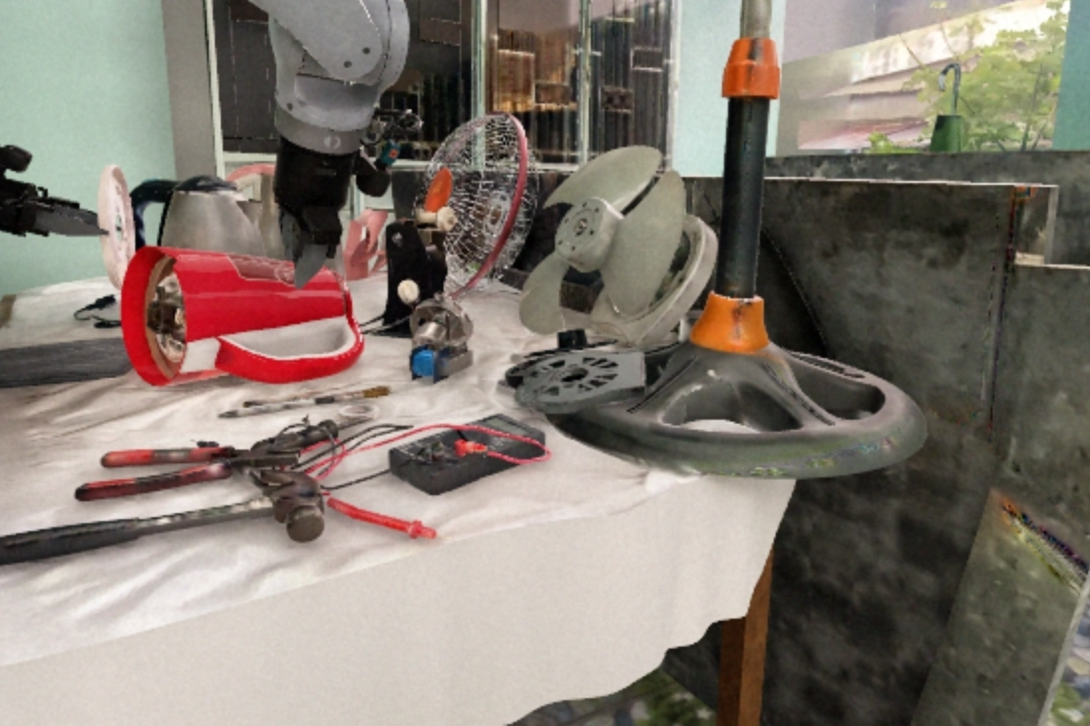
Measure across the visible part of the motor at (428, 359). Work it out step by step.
Real size ≈ 6.9 cm
Endpoints: (411, 371), (455, 342)
Size in the image = √((455 - 411)² + (371 - 342)²) = 53 px
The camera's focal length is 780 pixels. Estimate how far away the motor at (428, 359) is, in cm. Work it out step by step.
Distance from the camera = focal length · real size / size in the image = 780 · 6.9 / 53 = 101.5 cm
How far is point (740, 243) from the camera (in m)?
0.852
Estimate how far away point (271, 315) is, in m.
0.950
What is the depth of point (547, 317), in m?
1.239
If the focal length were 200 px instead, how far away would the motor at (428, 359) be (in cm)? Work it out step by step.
Distance from the camera = focal length · real size / size in the image = 200 · 6.9 / 53 = 26.0 cm
